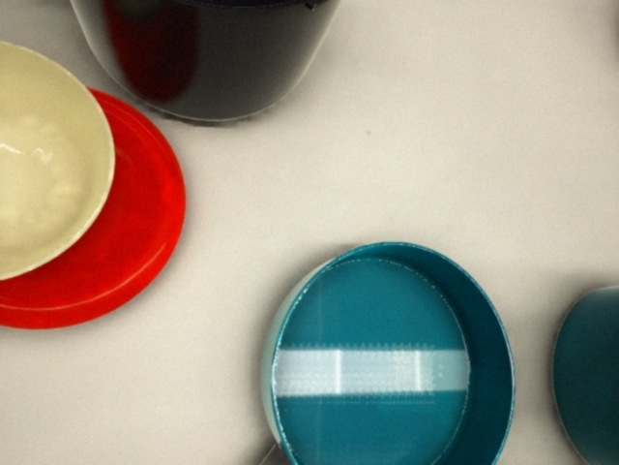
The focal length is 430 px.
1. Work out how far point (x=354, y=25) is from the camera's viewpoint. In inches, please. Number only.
9.5
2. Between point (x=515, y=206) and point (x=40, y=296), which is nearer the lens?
point (x=40, y=296)
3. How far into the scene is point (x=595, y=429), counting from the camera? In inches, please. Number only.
8.1
